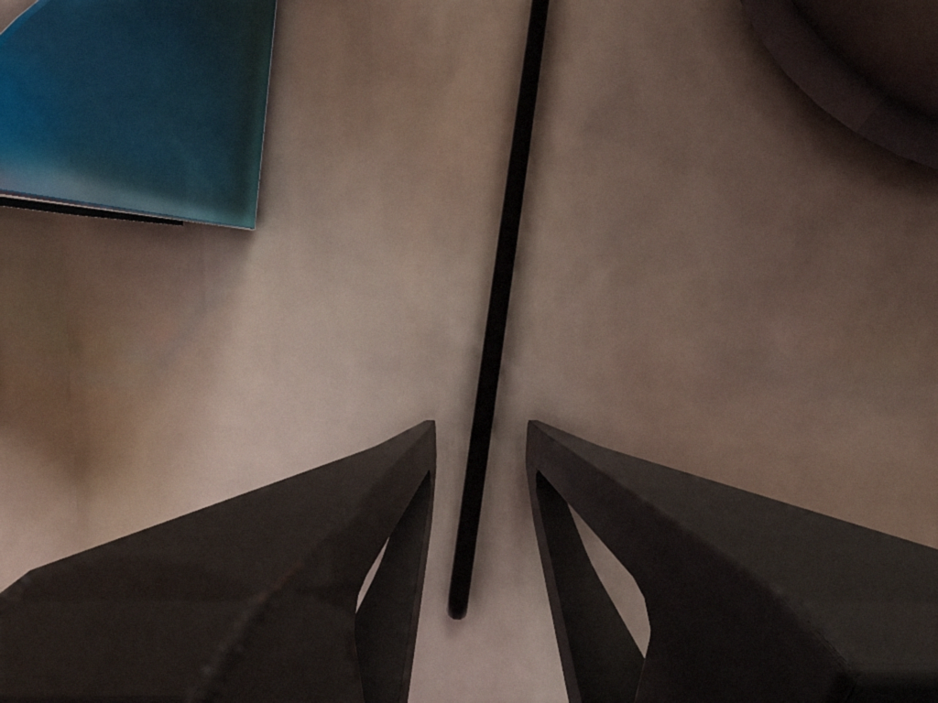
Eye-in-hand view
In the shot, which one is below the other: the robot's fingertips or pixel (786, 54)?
the robot's fingertips
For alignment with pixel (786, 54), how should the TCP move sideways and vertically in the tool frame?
0.069 metres to the right / 0.094 metres up
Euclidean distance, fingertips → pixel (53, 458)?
roughly 0.151 metres
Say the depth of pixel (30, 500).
roughly 0.115 metres
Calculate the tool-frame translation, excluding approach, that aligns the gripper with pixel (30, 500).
0.150 metres to the left / 0.029 metres down
